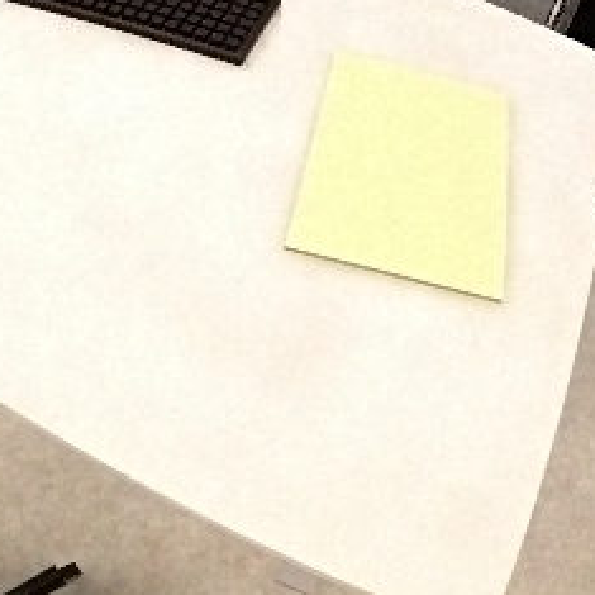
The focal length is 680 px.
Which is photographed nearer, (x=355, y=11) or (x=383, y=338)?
(x=383, y=338)

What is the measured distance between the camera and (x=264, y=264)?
1.992 ft

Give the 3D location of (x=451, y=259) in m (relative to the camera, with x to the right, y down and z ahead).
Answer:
(0.146, -0.035, 0.626)

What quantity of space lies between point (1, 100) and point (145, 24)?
0.621 ft

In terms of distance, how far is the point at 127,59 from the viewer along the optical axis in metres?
0.711

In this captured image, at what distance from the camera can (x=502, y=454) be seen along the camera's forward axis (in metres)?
0.549

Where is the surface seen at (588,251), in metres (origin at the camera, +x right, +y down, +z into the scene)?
(0.305, -0.044, 0.661)

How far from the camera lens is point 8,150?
0.633 metres

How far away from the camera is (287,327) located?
580mm

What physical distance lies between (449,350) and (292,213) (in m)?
0.195

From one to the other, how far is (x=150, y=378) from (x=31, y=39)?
452 millimetres

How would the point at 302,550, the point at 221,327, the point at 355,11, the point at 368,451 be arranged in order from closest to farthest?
the point at 302,550 < the point at 368,451 < the point at 221,327 < the point at 355,11

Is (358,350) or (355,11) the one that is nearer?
(358,350)

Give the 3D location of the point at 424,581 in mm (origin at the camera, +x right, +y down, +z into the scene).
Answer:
(101, 222, 492)

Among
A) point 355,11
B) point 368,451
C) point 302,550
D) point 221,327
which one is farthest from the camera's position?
point 355,11

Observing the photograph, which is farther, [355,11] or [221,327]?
[355,11]

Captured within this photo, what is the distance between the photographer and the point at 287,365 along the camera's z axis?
0.564 meters

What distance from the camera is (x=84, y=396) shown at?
52.8 centimetres

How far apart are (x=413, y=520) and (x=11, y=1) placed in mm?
746

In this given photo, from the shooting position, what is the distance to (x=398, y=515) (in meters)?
0.515

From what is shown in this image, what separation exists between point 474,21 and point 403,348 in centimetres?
48.9

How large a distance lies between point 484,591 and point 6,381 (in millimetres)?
426

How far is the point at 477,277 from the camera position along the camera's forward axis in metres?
0.621
